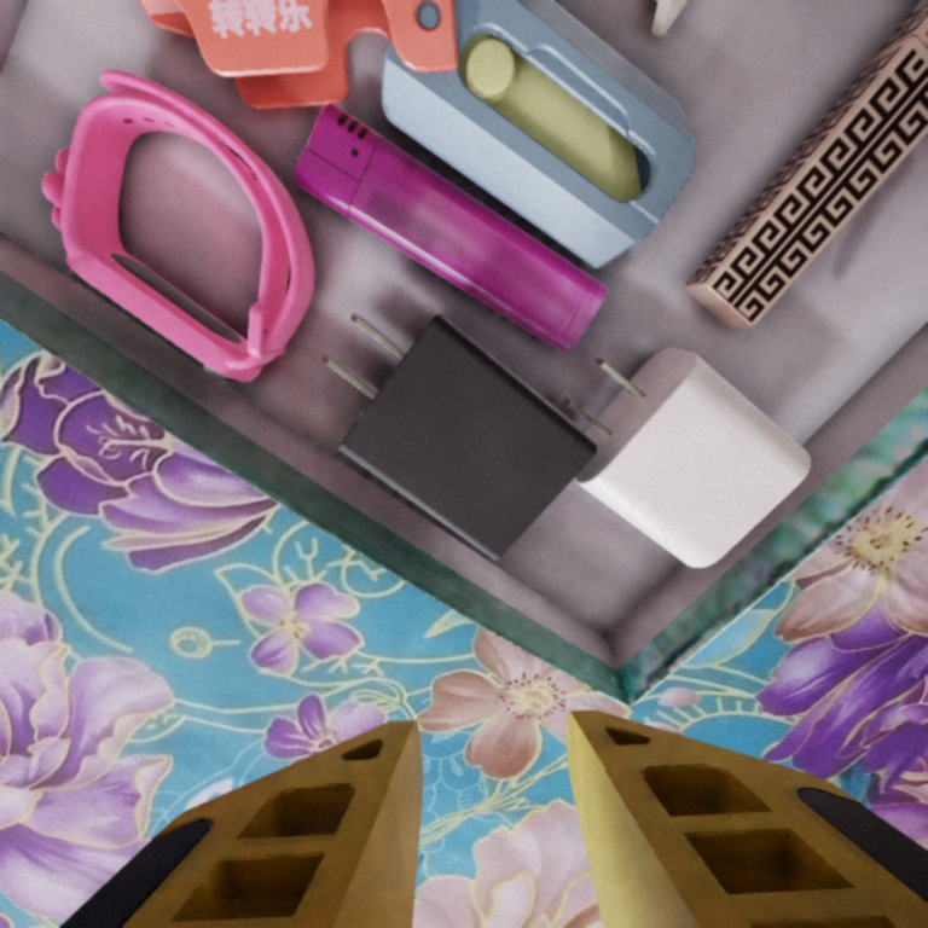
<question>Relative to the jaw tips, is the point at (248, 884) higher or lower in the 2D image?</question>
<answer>Lower.</answer>
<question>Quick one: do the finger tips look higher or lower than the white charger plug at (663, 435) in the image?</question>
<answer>Lower.</answer>
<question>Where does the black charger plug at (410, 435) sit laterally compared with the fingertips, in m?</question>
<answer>Left by 0.02 meters.</answer>
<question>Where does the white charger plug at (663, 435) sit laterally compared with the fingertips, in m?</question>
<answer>Right by 0.04 meters.</answer>
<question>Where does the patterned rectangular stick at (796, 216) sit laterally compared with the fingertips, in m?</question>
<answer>Right by 0.07 meters.</answer>
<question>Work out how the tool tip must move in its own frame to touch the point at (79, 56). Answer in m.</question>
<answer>Left by 0.10 meters, up by 0.13 meters, forward by 0.06 meters.</answer>
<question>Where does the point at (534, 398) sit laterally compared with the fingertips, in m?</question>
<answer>Right by 0.01 meters.</answer>
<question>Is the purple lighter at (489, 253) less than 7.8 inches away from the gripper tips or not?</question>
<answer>Yes.</answer>
